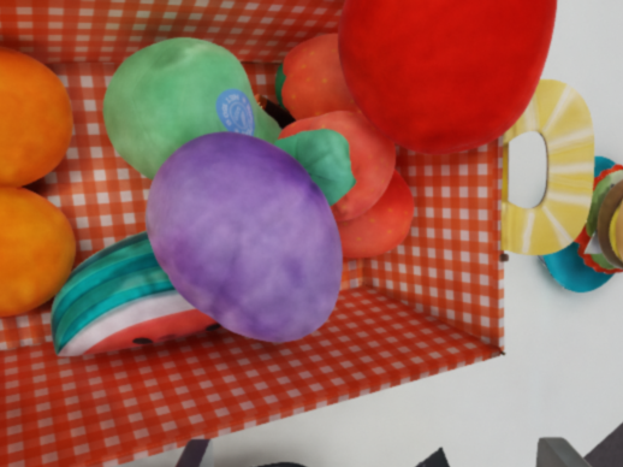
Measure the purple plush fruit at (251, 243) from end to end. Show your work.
Actual span ≈ 8.4 cm
Edges: (179, 147), (315, 329)
Span in pixels = sqrt((315 - 179)^2 + (329 - 147)^2) = 227 px
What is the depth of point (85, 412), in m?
0.227
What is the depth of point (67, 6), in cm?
21.2
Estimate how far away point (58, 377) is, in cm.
24.8
